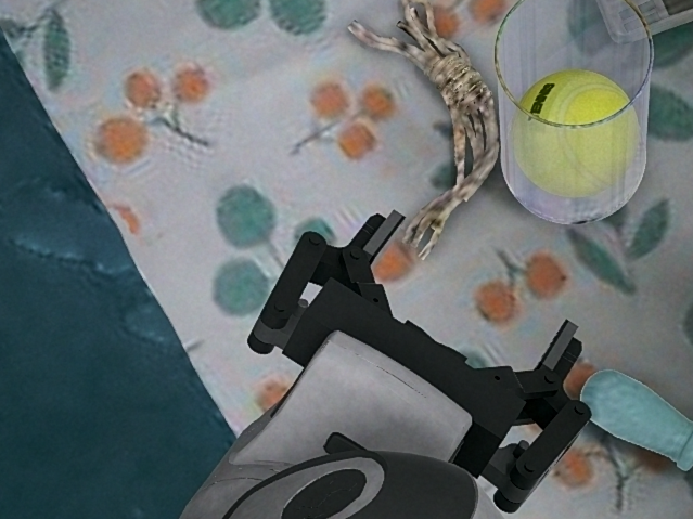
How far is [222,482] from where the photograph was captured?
34.19 inches

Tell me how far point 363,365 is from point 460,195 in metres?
0.388

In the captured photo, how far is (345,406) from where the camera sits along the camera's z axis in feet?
2.792

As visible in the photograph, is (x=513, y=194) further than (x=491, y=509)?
Yes

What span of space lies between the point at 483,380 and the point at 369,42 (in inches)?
16.21

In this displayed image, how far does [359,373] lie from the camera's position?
84.7cm

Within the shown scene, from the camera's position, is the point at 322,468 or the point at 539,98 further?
the point at 539,98

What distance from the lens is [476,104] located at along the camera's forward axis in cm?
124.4

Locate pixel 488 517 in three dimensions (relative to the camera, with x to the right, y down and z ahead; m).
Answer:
(0.048, 0.087, 0.768)

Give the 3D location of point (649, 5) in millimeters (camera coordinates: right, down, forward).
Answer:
(164, -138, 1241)

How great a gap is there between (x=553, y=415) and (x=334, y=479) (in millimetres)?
226

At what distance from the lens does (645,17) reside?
1239mm

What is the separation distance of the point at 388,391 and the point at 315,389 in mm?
28

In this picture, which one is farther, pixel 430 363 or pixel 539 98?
pixel 539 98

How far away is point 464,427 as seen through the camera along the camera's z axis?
2.787 feet

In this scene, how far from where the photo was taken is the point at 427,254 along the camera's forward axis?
1.222 m

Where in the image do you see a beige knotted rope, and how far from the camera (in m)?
(474, 89), 1.244 m

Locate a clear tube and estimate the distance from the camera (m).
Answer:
[593, 181], 1.158 m

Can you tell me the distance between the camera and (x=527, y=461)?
0.955 m
